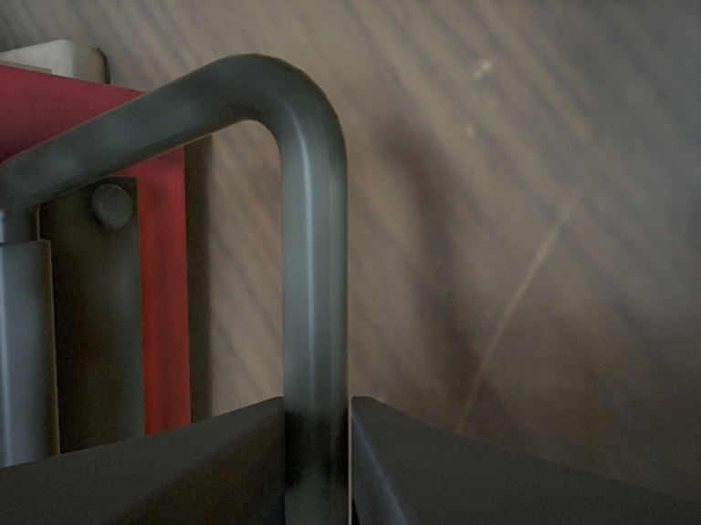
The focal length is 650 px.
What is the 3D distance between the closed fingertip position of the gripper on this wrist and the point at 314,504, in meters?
0.02

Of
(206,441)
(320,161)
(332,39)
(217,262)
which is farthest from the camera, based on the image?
(217,262)

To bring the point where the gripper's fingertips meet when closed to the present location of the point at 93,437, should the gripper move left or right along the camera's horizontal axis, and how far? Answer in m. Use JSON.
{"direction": "left", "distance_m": 0.043}

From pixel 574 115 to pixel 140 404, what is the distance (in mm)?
95

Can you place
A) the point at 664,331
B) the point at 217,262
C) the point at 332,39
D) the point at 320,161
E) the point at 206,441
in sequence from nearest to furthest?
1. the point at 206,441
2. the point at 320,161
3. the point at 664,331
4. the point at 332,39
5. the point at 217,262

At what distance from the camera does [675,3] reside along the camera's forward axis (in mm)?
94

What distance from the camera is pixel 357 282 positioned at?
127mm

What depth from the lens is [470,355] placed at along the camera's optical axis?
115 mm

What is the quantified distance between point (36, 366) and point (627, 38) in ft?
0.34

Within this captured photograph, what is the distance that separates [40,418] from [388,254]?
0.07 metres

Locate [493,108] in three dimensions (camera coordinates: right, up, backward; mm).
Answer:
(24, 26, -110)

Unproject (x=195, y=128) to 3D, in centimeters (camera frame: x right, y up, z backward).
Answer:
(-1.9, 1.6, -7.9)

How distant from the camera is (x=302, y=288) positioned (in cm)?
7.2

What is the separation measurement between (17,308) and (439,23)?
0.08m

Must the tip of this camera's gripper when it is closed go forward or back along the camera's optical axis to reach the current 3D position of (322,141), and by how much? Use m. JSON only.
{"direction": "back", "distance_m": 0.021}

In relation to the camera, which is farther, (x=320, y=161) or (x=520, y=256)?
(x=520, y=256)

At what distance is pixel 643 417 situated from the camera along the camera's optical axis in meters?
0.10

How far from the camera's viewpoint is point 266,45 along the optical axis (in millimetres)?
135

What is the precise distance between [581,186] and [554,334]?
0.03 metres

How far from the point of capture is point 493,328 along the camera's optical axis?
0.11 meters

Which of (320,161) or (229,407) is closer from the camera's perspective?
(320,161)

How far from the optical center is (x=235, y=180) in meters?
0.14

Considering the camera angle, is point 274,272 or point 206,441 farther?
point 274,272

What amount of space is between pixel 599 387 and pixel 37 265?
89 mm

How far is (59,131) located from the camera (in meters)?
0.11

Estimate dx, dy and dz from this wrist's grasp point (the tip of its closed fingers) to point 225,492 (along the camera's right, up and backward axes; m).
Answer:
(-0.005, 0.008, 0.044)

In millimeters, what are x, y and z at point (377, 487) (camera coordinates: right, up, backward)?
(2, -15, -43)
